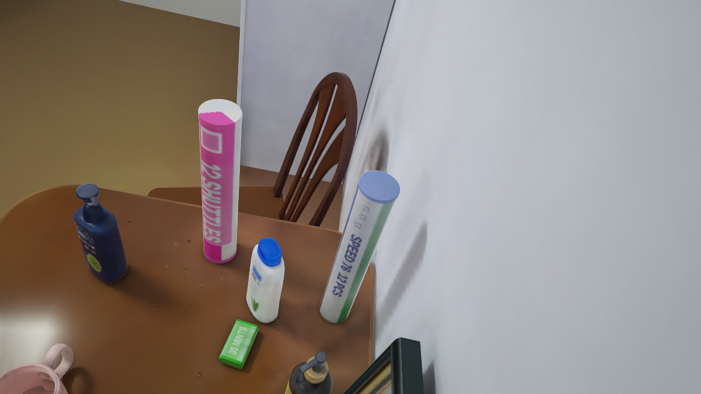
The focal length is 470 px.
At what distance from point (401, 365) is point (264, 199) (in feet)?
3.722

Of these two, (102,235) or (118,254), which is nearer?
(102,235)

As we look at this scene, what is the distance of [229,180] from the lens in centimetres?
87.7

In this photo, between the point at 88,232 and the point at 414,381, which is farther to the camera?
the point at 88,232

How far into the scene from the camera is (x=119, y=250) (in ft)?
3.005

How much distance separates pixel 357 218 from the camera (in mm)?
769

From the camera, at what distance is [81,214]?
2.805ft

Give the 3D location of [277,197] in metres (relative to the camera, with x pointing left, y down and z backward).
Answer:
(0.256, 0.001, -1.670)

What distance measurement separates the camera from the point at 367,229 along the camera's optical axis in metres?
0.777

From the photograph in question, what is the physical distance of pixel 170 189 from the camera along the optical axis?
5.235 ft

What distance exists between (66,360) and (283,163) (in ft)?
3.021

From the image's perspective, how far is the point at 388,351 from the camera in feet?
2.056

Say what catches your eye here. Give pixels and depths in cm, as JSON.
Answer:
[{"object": "white blue cylinder", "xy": [369, 216], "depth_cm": 75.3}, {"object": "brown wooden chair", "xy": [259, 205], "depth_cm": 162.9}, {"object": "pink white cylinder", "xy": [216, 162], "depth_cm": 83.3}, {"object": "dark blue pump bottle", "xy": [107, 236], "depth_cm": 86.1}]

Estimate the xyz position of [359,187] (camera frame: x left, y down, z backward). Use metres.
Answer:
(-0.014, -0.014, -0.738)

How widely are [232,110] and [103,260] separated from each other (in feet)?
1.281

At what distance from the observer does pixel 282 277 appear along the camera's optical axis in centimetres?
88.0

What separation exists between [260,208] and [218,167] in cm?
78.8

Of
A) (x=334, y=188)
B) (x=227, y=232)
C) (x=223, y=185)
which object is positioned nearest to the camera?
(x=223, y=185)
